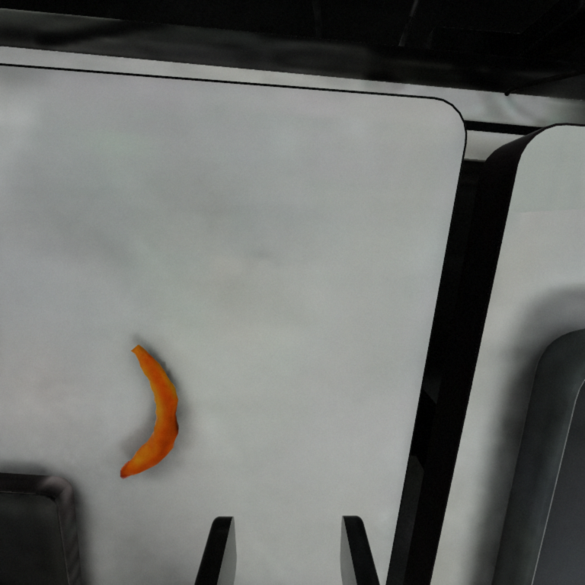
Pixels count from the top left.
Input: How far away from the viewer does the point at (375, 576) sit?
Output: ~7.6 cm
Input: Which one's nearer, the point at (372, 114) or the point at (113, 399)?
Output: the point at (372, 114)
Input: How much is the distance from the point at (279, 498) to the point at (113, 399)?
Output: ~11.8 cm
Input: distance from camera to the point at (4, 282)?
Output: ~15.5 cm
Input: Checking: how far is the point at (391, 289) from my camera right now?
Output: ~15.5 cm
